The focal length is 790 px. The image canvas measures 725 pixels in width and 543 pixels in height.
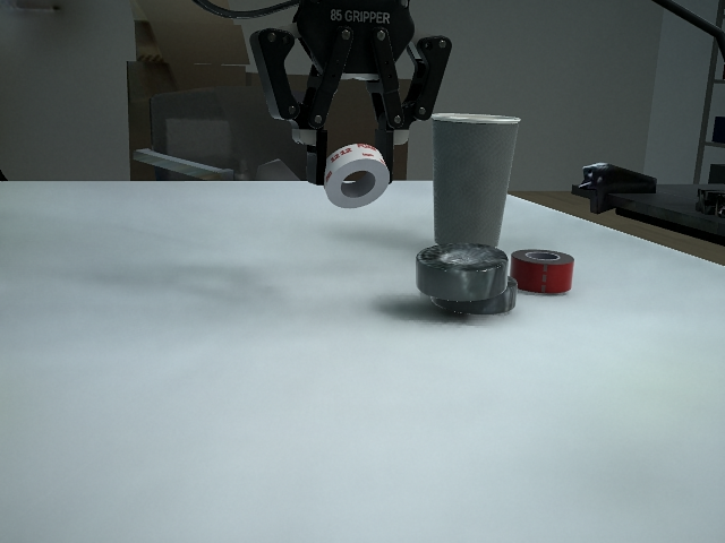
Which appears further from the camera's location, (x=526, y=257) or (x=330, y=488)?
(x=526, y=257)

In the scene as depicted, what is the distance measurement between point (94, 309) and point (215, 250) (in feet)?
0.688

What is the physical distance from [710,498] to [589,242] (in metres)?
0.560

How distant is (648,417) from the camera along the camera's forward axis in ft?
1.391

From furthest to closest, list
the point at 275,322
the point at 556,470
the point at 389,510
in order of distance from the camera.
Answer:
the point at 275,322
the point at 556,470
the point at 389,510

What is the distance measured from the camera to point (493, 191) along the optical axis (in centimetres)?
75.6

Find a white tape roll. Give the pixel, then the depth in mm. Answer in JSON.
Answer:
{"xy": [351, 163], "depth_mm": 529}

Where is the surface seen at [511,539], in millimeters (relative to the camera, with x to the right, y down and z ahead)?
(58, 104, 307)

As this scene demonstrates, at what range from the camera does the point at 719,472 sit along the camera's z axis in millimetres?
367

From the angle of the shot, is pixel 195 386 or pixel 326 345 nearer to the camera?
pixel 195 386

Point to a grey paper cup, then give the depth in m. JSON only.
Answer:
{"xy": [468, 139], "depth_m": 0.737}

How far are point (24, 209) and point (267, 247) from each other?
1.118 feet

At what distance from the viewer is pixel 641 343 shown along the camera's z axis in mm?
545

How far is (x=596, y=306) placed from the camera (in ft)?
2.073

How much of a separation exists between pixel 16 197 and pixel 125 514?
2.656 feet

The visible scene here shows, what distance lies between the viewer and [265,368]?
1.550ft

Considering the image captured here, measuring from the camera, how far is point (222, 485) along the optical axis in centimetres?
33.8

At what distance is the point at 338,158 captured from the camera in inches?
21.01

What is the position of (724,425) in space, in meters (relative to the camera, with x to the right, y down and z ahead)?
(0.191, 0.082, 0.418)
